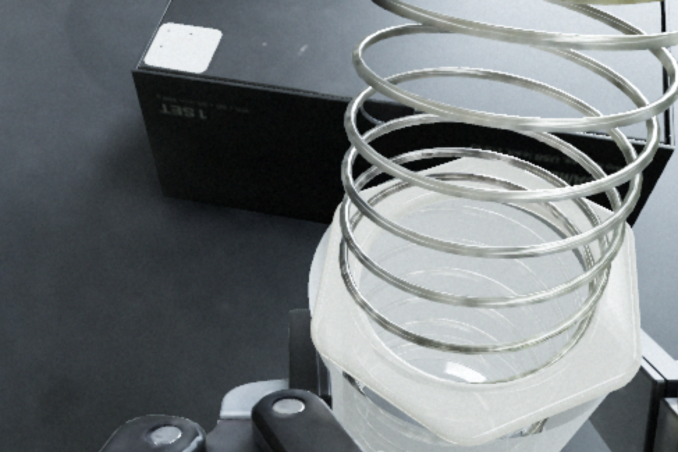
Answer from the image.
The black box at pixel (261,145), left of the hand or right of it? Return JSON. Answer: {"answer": "left"}
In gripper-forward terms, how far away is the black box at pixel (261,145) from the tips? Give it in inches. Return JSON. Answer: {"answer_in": 6.5}
